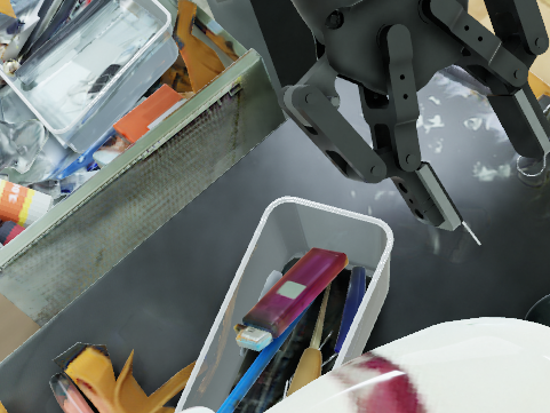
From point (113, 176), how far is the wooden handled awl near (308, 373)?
32.9 centimetres
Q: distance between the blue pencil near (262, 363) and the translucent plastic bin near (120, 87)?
43.4 centimetres
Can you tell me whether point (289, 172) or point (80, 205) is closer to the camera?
point (289, 172)
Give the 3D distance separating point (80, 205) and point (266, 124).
20.0 centimetres
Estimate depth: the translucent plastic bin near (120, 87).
91.9 centimetres
